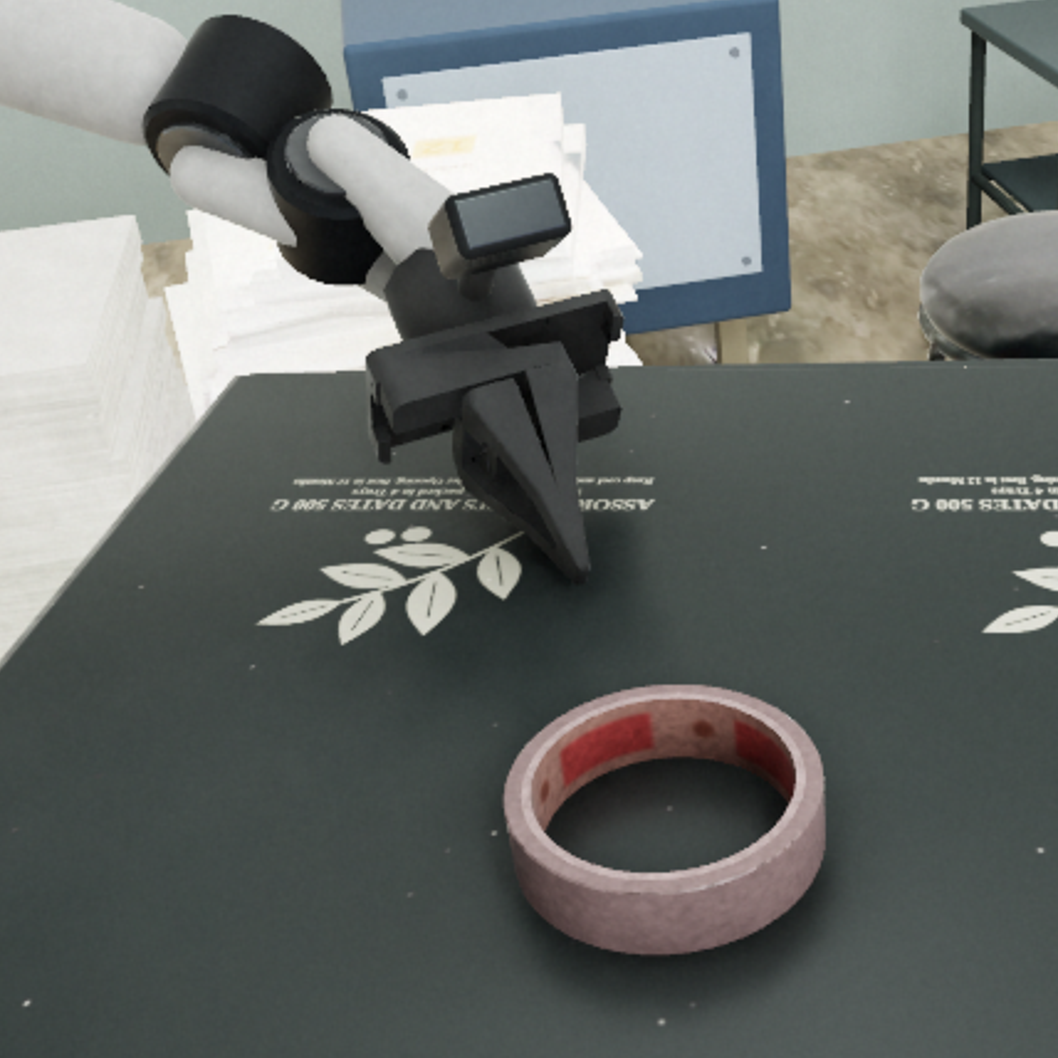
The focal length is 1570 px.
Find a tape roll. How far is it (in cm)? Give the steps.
Location: (601, 898)
Opposite edges: (507, 819), (825, 819)
Size in the image = 825 - 507 = 318 px
Real size ≈ 9.2 cm
Distance from the camera = focal length * real size / size in the image = 1570 * 9.2 / 318 = 45.4 cm
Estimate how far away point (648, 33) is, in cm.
234.0
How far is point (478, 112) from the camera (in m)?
2.122
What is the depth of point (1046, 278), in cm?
173.5
